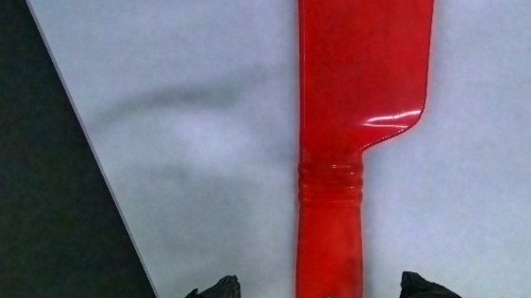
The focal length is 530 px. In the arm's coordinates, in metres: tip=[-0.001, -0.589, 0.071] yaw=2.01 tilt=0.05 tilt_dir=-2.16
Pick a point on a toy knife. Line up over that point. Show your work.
Toy knife: at (387, 15)
Going straight down, the gripper lands at: (318, 207)
Gap right in the picture: about 0.019 m
Gap up in the picture: about 0.064 m
Picture right, in the arm's axes = (cos(yaw), sin(yaw)) = (cos(2.01), sin(2.01)) = (-0.425, 0.905)
Picture up, in the arm's axes = (-sin(yaw), cos(yaw)) = (-0.905, -0.425)
Move = gap right * picture right + gap up * picture up = 0.019 * (-0.425, 0.905) + 0.064 * (-0.905, -0.425) = (-0.066, -0.010) m
New position = tip + move = (-0.001, -0.589) + (-0.066, -0.010) = (-0.067, -0.599) m
Length of the move = sqrt((-0.066)^2 + (-0.010)^2) = 0.067 m
Lined up before moving (within 0.02 m)? 0.067 >= 0.02, so no
